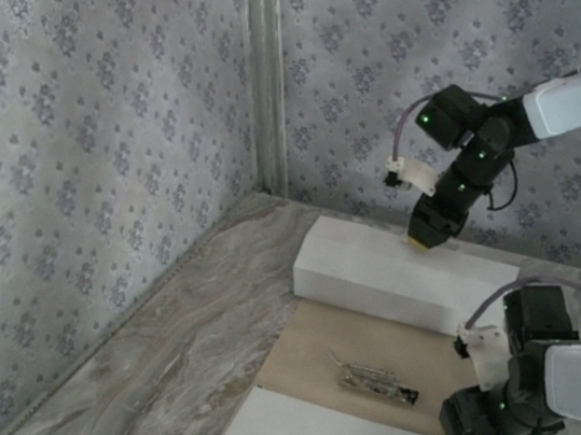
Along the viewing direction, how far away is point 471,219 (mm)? 1259mm
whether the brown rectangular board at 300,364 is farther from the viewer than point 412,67 no
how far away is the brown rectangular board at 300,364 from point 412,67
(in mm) 512mm
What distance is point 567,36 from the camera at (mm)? 1044mm
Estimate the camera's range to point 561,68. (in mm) 1070mm
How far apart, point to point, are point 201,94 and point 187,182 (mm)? 143mm
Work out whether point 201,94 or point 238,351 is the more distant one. point 201,94
